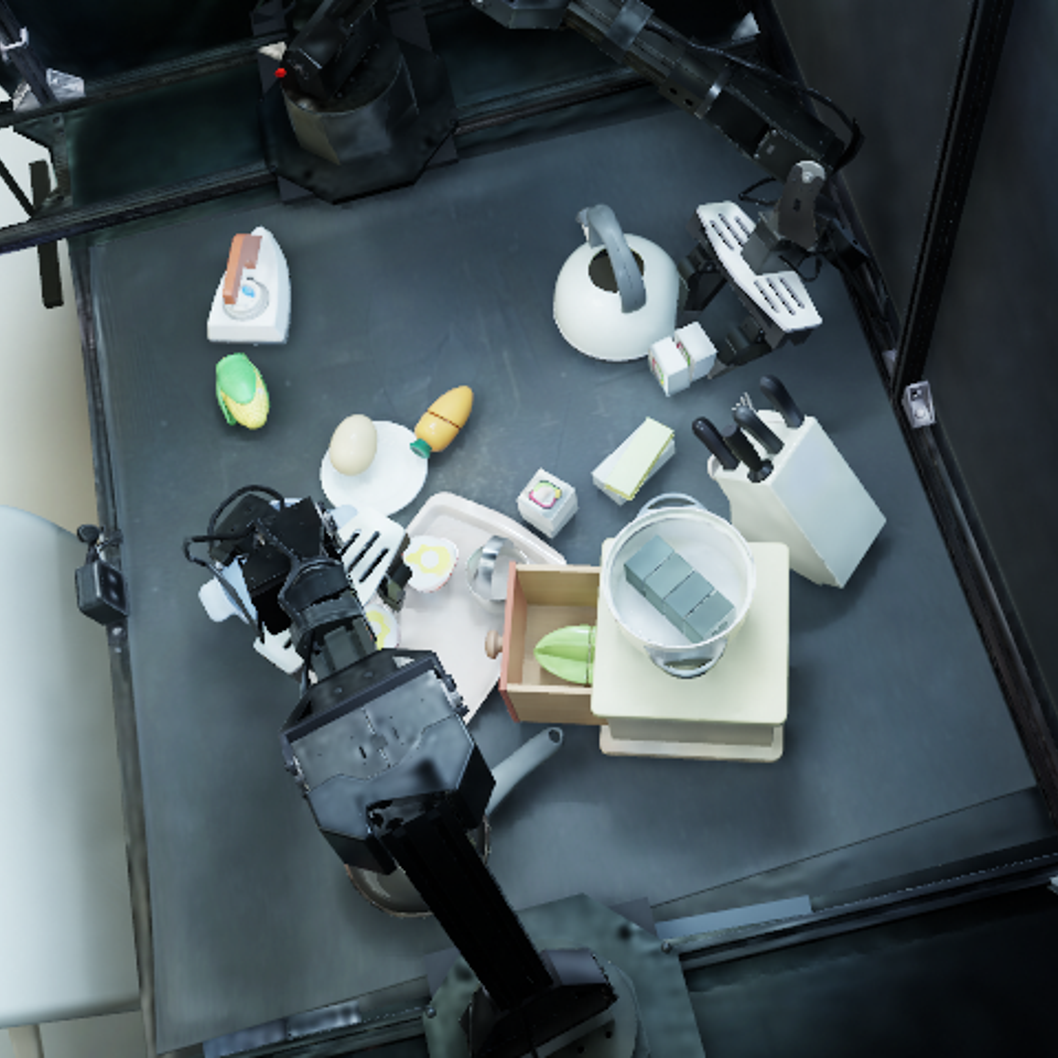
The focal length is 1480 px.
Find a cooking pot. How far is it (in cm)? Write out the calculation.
Position in the image: (726, 567)
Edge pixels: (630, 642), (731, 524)
Span in the image = sqrt((731 - 630)^2 + (642 - 524)^2) = 155 px
True span: about 11.9 cm
Depth = focal length * true span / span in the image = 1480 * 11.9 / 155 = 113.6 cm
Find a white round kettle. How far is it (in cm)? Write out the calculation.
Position in the image: (622, 296)
Edge pixels: (599, 361), (637, 236)
Span in the image = sqrt((637 - 599)^2 + (361 - 236)^2) = 131 px
True span: about 12.1 cm
Depth = focal length * true span / span in the image = 1480 * 12.1 / 131 = 136.7 cm
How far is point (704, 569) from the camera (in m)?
1.18
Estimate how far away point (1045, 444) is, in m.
1.04
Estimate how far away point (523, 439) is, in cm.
137.7
